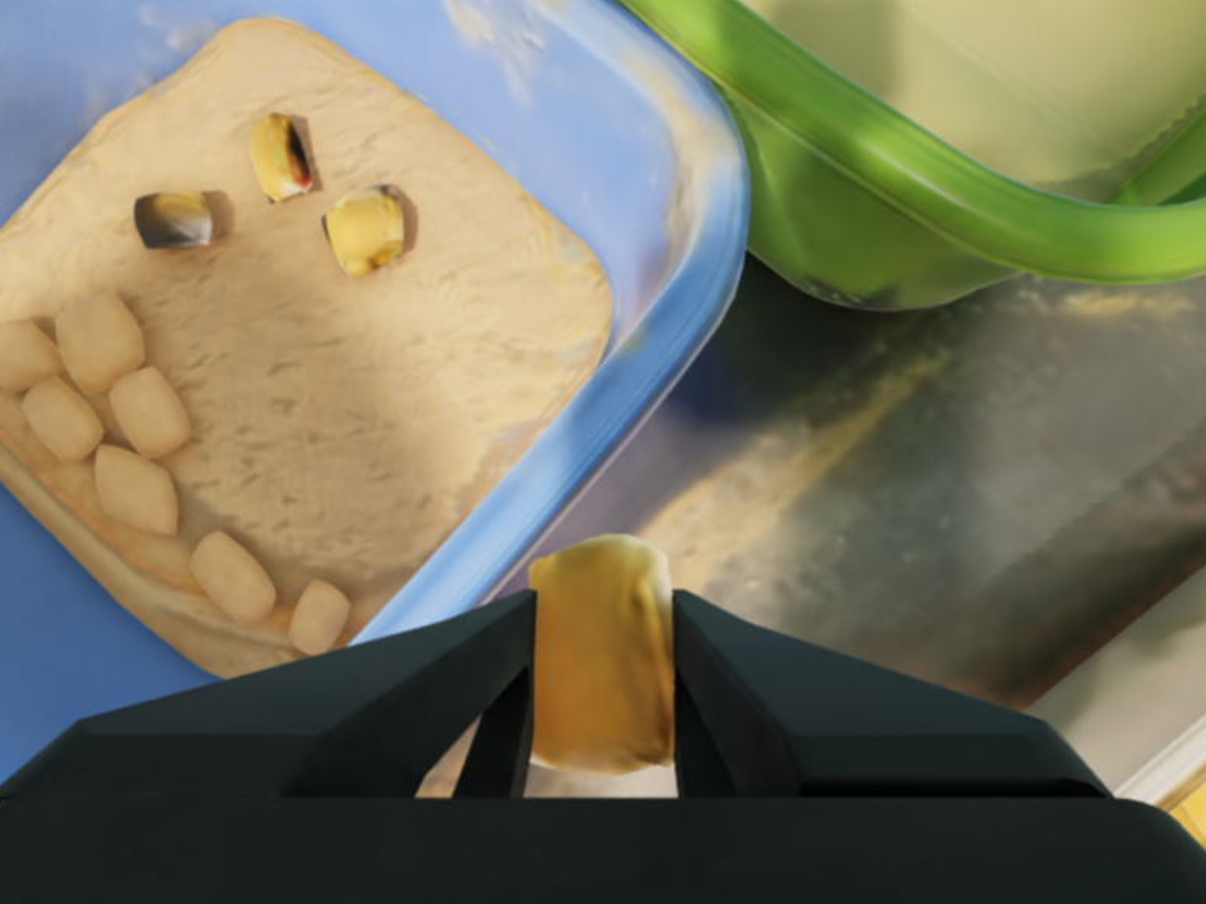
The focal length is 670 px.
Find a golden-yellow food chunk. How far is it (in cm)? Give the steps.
Location: (584, 669)
Endpoints: (600, 535), (602, 776)
Span in the image = √((602 − 600)² + (776 − 535)²) = 241 px
Real span ≈ 3.7 cm
Depth = focal length × real span / span in the image = 670 × 3.7 / 241 = 10.3 cm
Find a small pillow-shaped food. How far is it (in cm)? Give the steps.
Location: (174, 211)
Endpoints: (134, 222), (212, 218)
Span in the image = √((212 − 134)² + (222 − 218)²) = 78 px
Real span ≈ 2.9 cm
Depth = focal length × real span / span in the image = 670 × 2.9 / 78 = 24.9 cm
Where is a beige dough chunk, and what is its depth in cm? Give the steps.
Location: (223, 582)
Endpoints: (198, 544), (267, 613)
Span in the image = √((267 − 198)² + (613 − 544)²) = 98 px
Real span ≈ 3.6 cm
Depth = focal length × real span / span in the image = 670 × 3.6 / 98 = 24.6 cm
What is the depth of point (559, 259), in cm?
27.5
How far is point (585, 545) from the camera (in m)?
0.113
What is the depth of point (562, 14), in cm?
19.9
